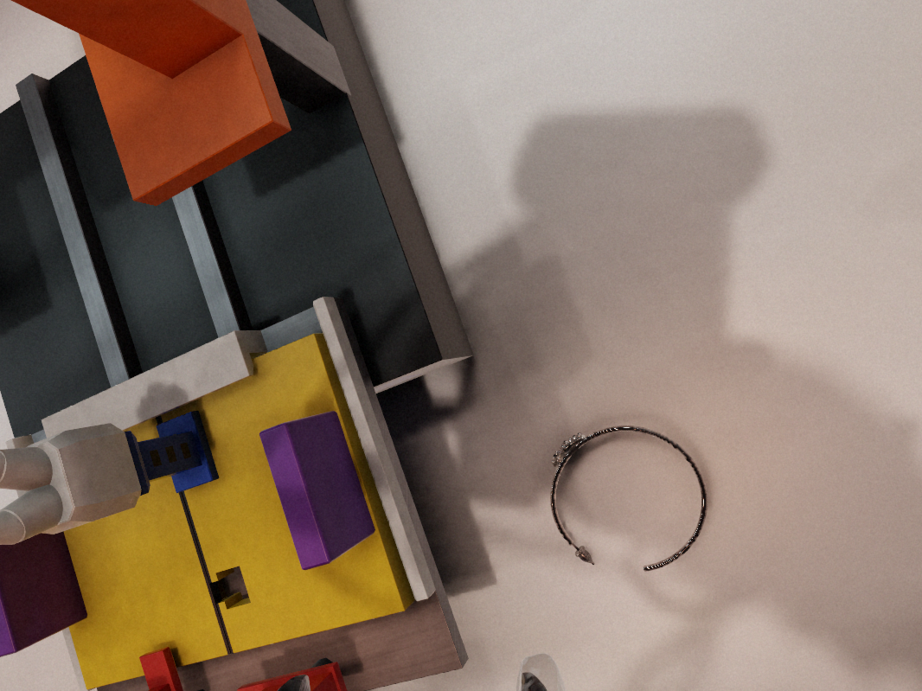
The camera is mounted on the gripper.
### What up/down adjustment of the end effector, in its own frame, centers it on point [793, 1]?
Up by 5.0 in.

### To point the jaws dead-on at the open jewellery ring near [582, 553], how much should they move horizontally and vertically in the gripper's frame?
Right by 1.8 in / down by 2.3 in.

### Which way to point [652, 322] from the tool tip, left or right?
Right.

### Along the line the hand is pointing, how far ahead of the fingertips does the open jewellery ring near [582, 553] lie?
About 4.6 in.

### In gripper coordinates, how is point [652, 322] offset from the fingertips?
Right by 2.8 in / up by 0.9 in / forward by 5.4 in.

